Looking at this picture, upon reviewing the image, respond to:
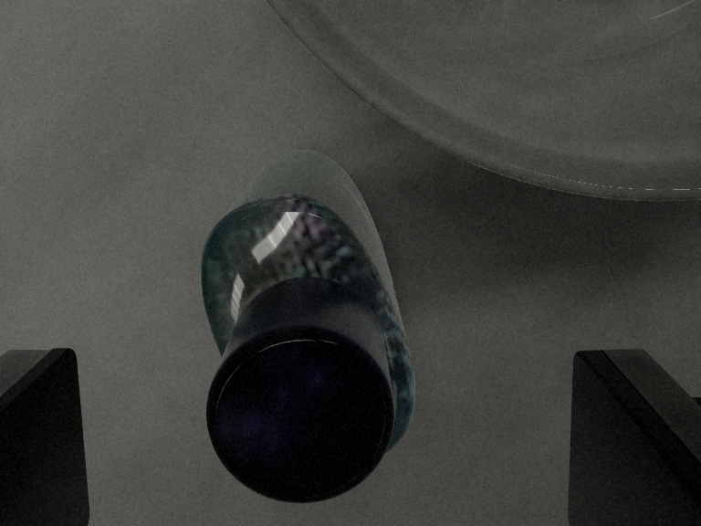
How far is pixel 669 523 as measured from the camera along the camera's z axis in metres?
0.064

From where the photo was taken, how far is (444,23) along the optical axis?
18.4cm

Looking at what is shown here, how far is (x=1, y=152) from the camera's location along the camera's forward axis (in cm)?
21.1

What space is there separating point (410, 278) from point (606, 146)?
0.080 m

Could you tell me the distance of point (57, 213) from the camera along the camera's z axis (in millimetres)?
214

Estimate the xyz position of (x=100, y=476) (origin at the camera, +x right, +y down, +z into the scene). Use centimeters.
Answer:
(-6.8, 5.8, 23.0)

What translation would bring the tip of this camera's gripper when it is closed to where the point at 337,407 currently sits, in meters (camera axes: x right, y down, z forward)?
(0.002, -0.001, 0.006)

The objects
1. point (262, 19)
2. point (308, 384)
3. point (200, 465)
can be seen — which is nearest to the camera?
point (308, 384)

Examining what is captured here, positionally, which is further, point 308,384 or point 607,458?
point 308,384

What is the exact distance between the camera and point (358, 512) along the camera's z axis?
234mm

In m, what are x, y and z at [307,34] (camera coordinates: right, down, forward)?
(-0.006, -0.034, 0.126)

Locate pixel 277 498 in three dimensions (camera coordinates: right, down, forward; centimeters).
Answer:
(-0.9, 3.0, 10.7)

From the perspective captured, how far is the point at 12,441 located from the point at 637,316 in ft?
0.595

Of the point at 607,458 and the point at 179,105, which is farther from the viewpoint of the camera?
the point at 179,105

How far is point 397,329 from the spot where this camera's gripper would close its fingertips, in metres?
0.040

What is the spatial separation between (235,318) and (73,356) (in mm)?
42

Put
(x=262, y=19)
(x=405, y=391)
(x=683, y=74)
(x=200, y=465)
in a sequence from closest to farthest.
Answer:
(x=405, y=391)
(x=683, y=74)
(x=262, y=19)
(x=200, y=465)

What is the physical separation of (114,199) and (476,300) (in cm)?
9.6

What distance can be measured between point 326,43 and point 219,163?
9.1 centimetres

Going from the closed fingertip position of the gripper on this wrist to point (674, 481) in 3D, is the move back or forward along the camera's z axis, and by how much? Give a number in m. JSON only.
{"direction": "back", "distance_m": 0.035}

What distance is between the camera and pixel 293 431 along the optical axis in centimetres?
10.4

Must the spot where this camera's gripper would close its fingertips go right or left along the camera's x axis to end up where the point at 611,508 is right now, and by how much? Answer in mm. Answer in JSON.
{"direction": "right", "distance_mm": 28}

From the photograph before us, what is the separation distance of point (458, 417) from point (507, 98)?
94 mm

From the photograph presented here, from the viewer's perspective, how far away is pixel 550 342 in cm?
22.4

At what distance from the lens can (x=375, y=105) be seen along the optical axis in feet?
0.421

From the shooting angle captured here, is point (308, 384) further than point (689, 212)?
No

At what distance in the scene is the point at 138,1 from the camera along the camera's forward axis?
8.01 inches
